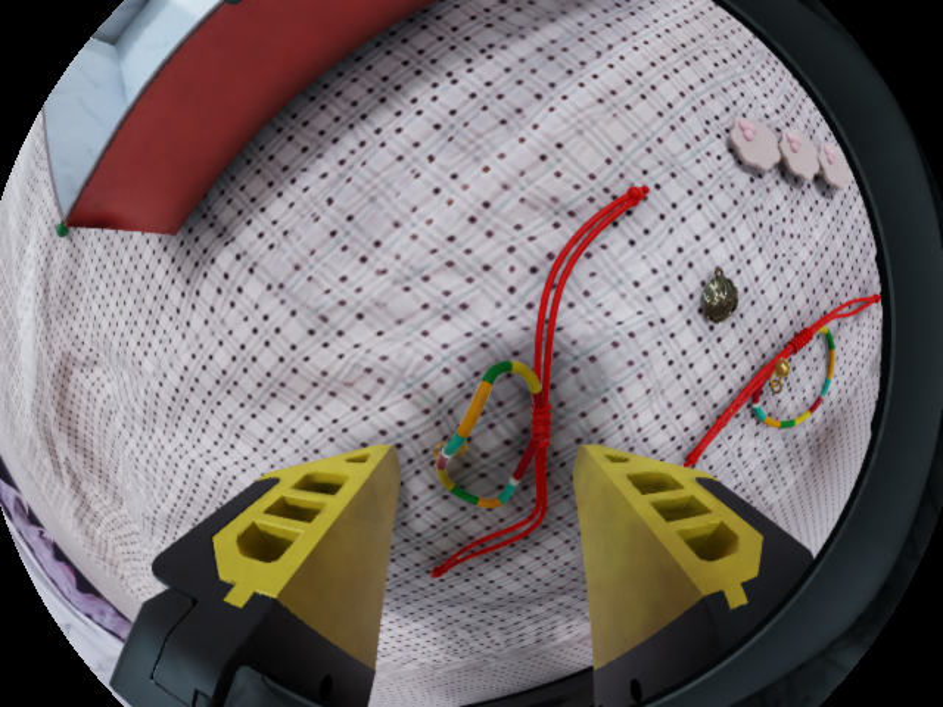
**Question:** The dark bronze earring seen at <721, 286> within 10 cm of the fingers' ends?
**Answer:** yep

**Question:** Which is in closer range of the fingertips, the point at <276, 96> or the pink flower hair clip seen at <799, 161>?
**Answer:** the point at <276, 96>

**Question:** I want to know the distance between the gripper fingertips and the point at <370, 3>. Round it.
**Answer:** 13 cm

**Question:** Check the distance from my fingertips to the point at <329, 24>. Round it.
**Answer:** 13 cm

